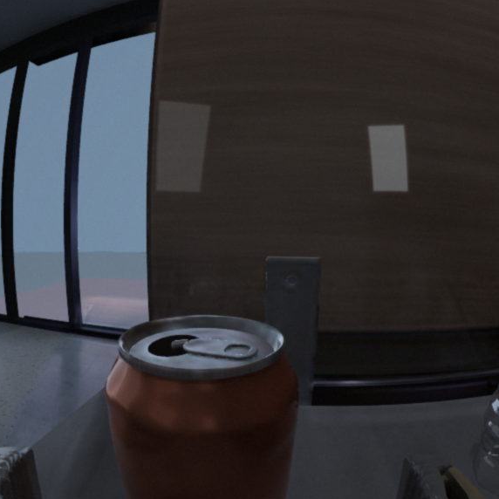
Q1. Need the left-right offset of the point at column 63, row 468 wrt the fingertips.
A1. Left: 107mm

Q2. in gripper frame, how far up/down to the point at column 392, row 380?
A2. Down: 19mm

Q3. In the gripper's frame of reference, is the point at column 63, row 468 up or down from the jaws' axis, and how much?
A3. Down: 51mm

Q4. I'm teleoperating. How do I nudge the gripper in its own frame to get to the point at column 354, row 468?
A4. Right: 91mm, down: 50mm, forward: 91mm

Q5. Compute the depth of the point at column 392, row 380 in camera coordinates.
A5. Roughly 291mm

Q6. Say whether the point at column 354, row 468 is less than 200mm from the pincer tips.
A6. Yep

